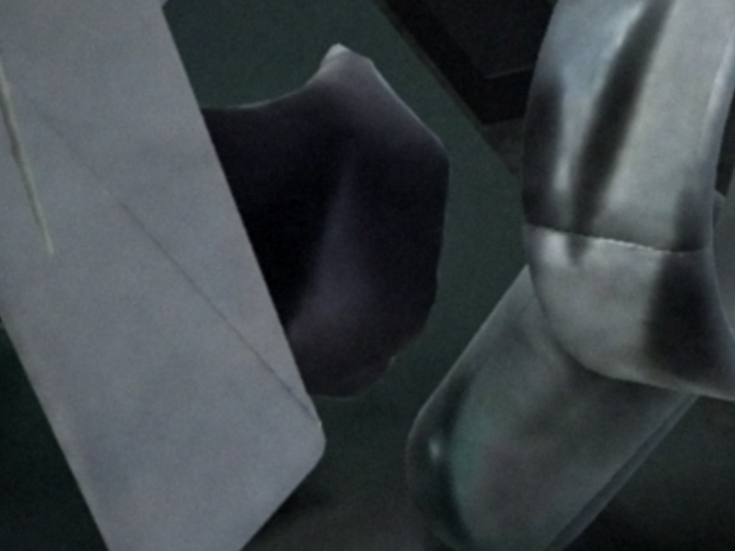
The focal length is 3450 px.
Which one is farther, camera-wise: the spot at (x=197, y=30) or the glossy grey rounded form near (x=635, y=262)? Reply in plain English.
That would be the spot at (x=197, y=30).
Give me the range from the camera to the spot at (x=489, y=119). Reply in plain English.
Looks like 204.4 centimetres.
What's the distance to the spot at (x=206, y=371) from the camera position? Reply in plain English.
Its depth is about 40.2 centimetres.
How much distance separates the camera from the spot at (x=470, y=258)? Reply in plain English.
Close to 62.1 centimetres.
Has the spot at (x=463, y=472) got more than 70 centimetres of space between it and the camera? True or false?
false
